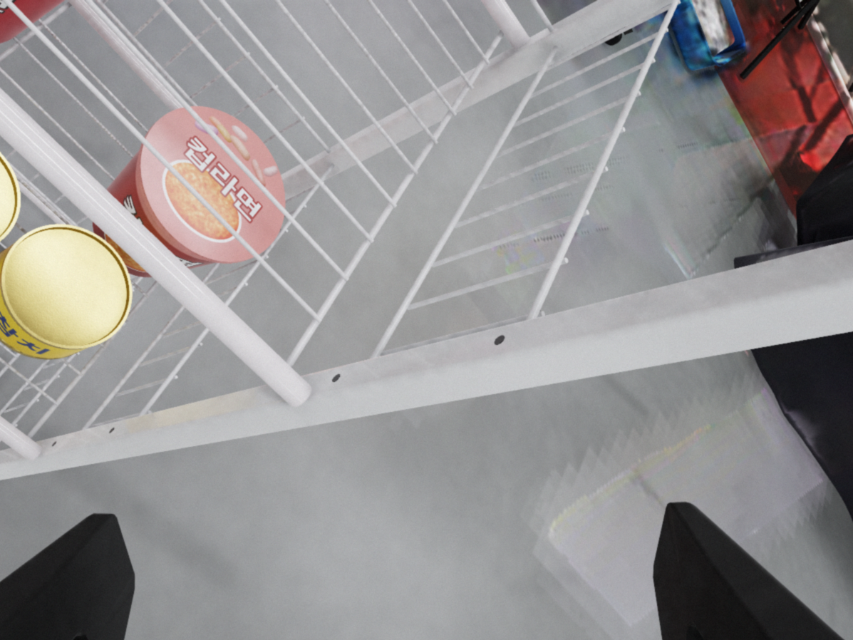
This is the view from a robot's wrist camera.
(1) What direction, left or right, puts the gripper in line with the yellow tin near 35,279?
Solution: It's left for the yellow tin near 35,279.
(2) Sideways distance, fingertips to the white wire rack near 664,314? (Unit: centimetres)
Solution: 6.2 cm to the right, roughly.
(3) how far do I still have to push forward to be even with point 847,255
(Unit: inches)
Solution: I'd say 3.1 in.
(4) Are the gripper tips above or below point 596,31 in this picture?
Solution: In the picture, the gripper tips are below point 596,31.
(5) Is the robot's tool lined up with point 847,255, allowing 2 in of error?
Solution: No
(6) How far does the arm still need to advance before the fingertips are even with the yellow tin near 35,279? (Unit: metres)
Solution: Still 0.331 m.
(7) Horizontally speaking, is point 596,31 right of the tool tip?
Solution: Yes
